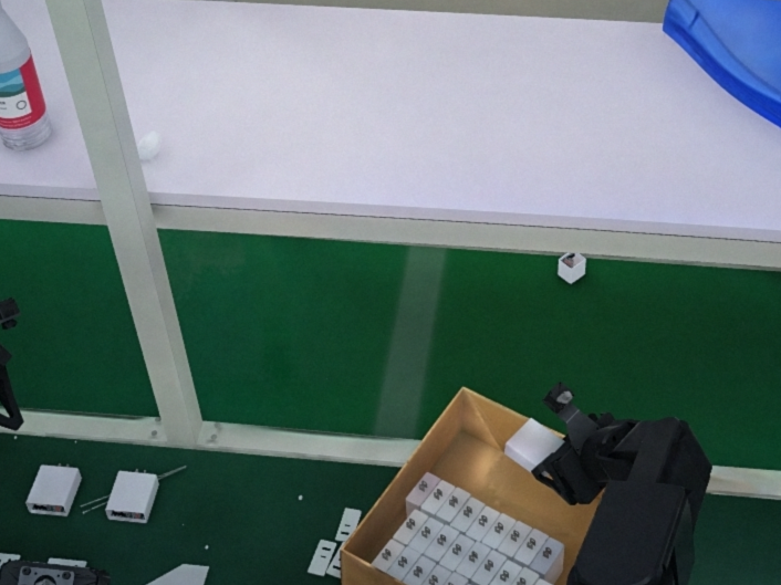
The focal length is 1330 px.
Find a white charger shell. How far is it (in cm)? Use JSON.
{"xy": [44, 494], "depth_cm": 178.8}
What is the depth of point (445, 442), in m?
1.839
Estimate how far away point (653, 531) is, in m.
1.272
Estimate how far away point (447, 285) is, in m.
2.089
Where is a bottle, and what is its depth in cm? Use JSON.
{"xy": [8, 79], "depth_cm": 156.0}
